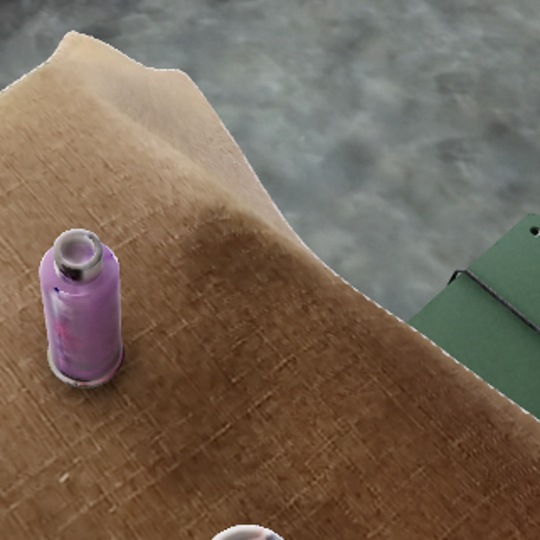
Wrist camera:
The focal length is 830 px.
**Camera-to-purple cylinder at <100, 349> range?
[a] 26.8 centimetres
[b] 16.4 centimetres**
[a]

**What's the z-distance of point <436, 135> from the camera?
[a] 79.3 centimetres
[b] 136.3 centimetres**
[b]

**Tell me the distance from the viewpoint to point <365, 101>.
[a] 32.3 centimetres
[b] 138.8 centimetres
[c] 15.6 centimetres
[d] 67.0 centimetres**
[b]

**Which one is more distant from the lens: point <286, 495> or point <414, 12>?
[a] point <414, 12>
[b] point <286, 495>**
[a]

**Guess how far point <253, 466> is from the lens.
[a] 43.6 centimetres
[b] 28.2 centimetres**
[b]

